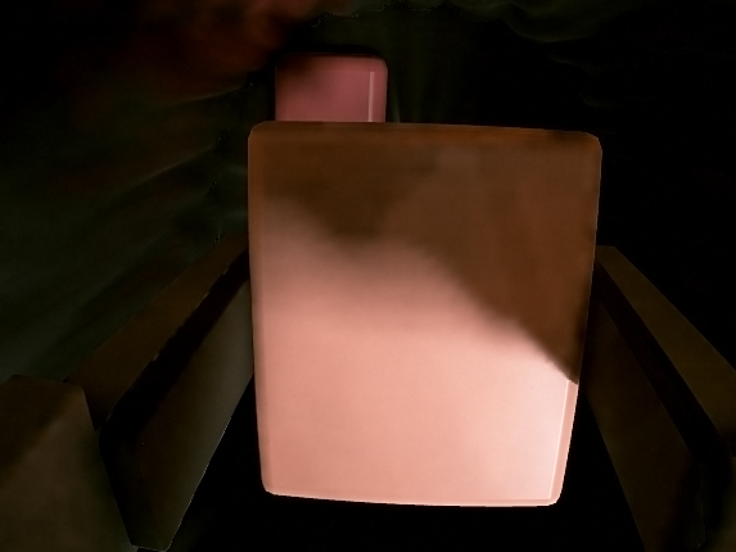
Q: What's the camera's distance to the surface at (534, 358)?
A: Around 6.6cm.
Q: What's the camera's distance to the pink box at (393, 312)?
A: Around 6.6cm.
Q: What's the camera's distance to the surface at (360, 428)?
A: Around 7.0cm.
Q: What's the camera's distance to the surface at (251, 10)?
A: Around 16.7cm.
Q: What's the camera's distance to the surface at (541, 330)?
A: Around 6.5cm.
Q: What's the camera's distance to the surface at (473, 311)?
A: Around 6.6cm.
